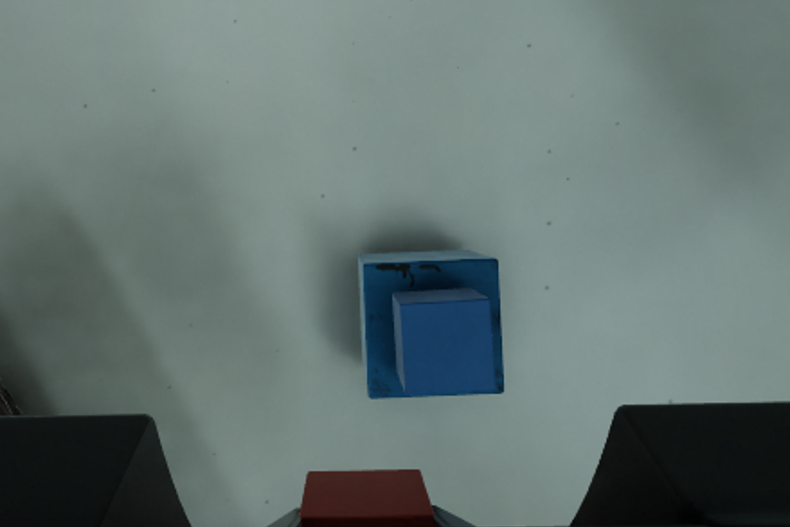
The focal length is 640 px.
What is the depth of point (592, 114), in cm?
28.8
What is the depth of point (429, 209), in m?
0.29
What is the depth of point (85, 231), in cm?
28.6
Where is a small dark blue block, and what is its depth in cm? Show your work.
Position in the image: (450, 337)
Opposite edges: (440, 289), (446, 392)
Apparent size = sqrt((446 - 440)^2 + (392 - 289)^2) = 103 px
True size ≈ 3.5 cm
Distance = focal length * true size / apparent size = 640 * 3.5 / 103 = 21.7 cm
